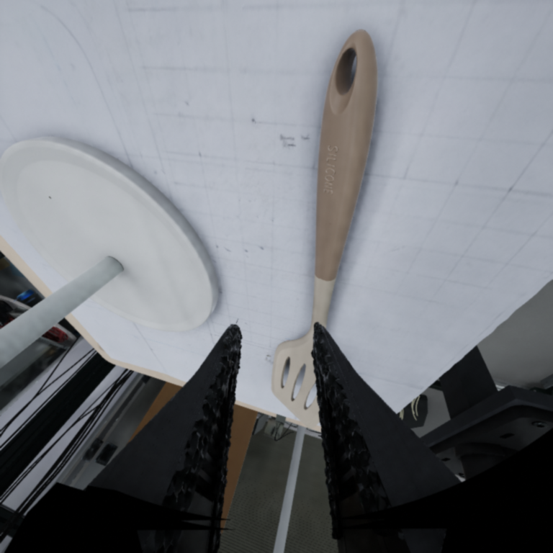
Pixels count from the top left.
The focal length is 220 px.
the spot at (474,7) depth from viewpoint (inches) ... 3
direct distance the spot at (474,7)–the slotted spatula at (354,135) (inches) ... 2
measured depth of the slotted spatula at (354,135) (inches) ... 4
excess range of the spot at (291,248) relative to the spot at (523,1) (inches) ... 3
